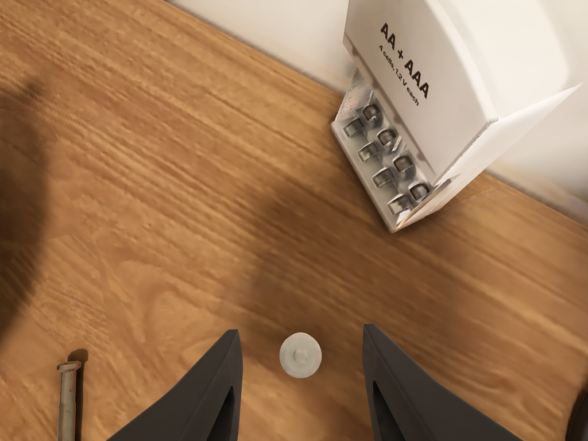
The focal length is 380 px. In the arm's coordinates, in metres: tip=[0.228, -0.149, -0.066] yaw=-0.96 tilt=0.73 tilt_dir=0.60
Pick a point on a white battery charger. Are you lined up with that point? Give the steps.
White battery charger: at (466, 93)
Going straight down, the gripper lands at: (301, 341)
Offset right in the picture ≈ 0.042 m
Offset up in the picture ≈ 0.057 m
Picture right, in the arm's axes = (cos(yaw), sin(yaw)) = (cos(-0.96), sin(-0.96)) = (0.574, -0.819)
Picture up, in the arm's axes = (-sin(yaw), cos(yaw)) = (0.819, 0.574)
Move = offset right × picture right + offset up × picture up = 0.042 × (0.574, -0.819) + 0.057 × (0.819, 0.574) = (0.071, -0.002) m
Target = tip + move = (0.228, -0.149) + (0.071, -0.002) = (0.299, -0.151) m
Length of the move = √(0.071² + (-0.002)²) = 0.071 m
Lined up (within 0.02 m)? 0.071 ≥ 0.02, so no
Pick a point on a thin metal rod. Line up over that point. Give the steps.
Thin metal rod: at (66, 396)
Going straight down, the gripper lands at: (301, 341)
Offset right in the picture ≈ -0.102 m
Offset up in the picture ≈ -0.020 m
Picture right, in the arm's axes = (cos(yaw), sin(yaw)) = (cos(-0.96), sin(-0.96)) = (0.574, -0.819)
Picture up, in the arm's axes = (-sin(yaw), cos(yaw)) = (0.819, 0.574)
Move = offset right × picture right + offset up × picture up = -0.102 × (0.574, -0.819) + (-0.020) × (0.819, 0.574) = (-0.075, 0.072) m
Target = tip + move = (0.228, -0.149) + (-0.075, 0.072) = (0.153, -0.077) m
Length of the move = √((-0.075)² + 0.072²) = 0.104 m
Lined up before moving (within 0.02 m)? 0.104 ≥ 0.02, so no
